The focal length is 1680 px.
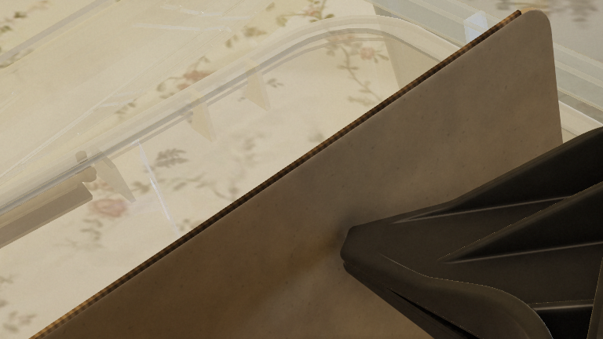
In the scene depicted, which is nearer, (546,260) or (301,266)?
(546,260)

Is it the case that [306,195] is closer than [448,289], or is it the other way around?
[448,289]

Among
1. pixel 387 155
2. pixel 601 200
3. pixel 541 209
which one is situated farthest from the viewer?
pixel 387 155

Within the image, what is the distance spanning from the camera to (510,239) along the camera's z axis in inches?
14.95

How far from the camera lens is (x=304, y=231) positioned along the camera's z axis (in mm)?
410

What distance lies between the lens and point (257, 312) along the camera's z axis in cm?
41.0

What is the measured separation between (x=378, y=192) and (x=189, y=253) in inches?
2.46

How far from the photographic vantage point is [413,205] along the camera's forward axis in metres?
0.44

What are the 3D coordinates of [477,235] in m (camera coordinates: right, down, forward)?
(0.041, 0.016, 0.394)

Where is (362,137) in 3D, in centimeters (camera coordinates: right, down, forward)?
(1.5, -0.8, 41.2)

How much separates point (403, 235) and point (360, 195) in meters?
0.02

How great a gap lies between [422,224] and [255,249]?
41 mm

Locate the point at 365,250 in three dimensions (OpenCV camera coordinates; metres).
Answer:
(0.015, 0.020, 0.405)

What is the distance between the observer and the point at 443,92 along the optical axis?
42.8 cm

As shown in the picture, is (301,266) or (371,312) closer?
(301,266)

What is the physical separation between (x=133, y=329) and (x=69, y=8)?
822 millimetres

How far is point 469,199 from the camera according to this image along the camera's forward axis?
0.40 m

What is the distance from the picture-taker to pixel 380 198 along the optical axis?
16.80 inches

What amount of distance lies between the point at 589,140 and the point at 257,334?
0.310 ft

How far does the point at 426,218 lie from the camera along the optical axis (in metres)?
0.41

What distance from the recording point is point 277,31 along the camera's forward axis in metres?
1.13

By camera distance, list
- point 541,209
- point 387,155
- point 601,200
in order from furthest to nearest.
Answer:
1. point 387,155
2. point 541,209
3. point 601,200

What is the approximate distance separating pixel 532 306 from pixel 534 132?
13.0 centimetres
